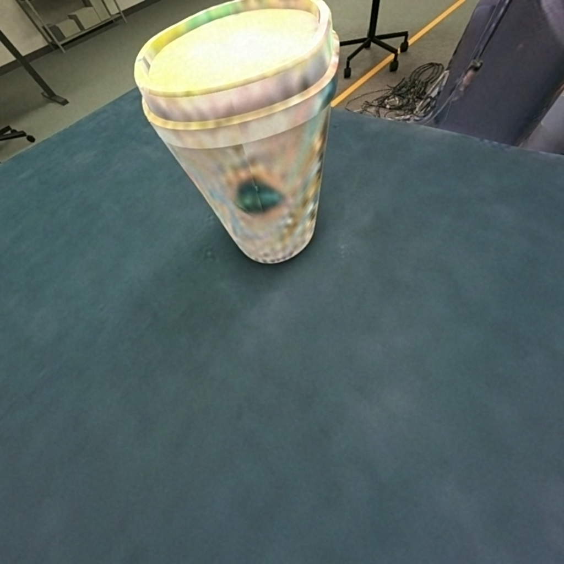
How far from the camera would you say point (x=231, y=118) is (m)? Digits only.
0.066

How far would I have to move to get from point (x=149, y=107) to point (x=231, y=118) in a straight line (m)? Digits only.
0.032

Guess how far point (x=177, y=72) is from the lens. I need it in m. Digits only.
0.077

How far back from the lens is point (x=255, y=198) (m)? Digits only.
0.095

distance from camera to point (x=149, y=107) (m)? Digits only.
0.075

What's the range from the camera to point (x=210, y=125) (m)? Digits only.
0.067

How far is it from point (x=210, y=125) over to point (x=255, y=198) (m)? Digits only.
0.032

